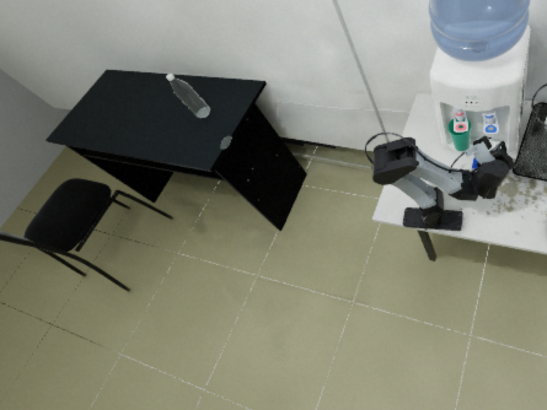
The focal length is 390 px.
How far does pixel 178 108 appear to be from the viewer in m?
2.166

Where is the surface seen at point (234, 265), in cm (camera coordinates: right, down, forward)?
(-16.0, 35.0, 247.1)

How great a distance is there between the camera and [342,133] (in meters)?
2.102

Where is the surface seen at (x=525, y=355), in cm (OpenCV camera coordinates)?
(109.2, 66.0, 148.6)

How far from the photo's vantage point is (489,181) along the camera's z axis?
3.105 ft

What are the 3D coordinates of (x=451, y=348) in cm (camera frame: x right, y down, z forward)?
(82.4, 65.6, 165.8)

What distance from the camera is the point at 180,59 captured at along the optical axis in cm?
219.8

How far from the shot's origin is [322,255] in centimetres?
221.1

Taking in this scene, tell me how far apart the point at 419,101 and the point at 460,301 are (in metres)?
0.967

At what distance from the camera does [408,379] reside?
1.699 meters

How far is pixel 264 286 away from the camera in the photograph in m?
2.302

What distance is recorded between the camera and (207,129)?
1988 mm

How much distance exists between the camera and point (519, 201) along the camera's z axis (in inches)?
43.91
